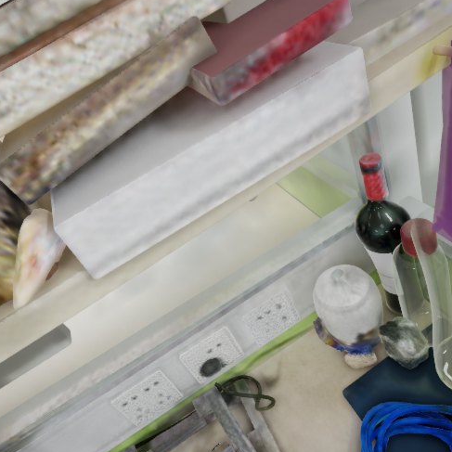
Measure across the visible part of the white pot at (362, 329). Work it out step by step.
Real size ≈ 9.0 cm
Edges: (323, 324), (382, 306)
Apparent size = √((382 − 323)² + (324 − 306)²) = 62 px
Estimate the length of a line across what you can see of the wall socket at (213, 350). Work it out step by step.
Real size ≈ 8.6 cm
Edges: (187, 369), (234, 337)
Apparent size = √((234 − 187)² + (369 − 337)²) = 57 px
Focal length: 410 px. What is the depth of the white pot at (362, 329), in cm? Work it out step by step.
Distance = focal length × real size ÷ apparent size = 410 × 9.0 ÷ 62 = 59.5 cm
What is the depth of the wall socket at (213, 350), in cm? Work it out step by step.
Distance = focal length × real size ÷ apparent size = 410 × 8.6 ÷ 57 = 61.9 cm
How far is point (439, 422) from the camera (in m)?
0.542
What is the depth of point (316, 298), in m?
0.614
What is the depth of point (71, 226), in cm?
20.4
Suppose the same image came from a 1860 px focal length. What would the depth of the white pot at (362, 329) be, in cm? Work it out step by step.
Distance = focal length × real size ÷ apparent size = 1860 × 9.0 ÷ 62 = 270.0 cm
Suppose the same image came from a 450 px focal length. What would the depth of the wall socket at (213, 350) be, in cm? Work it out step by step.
Distance = focal length × real size ÷ apparent size = 450 × 8.6 ÷ 57 = 67.9 cm
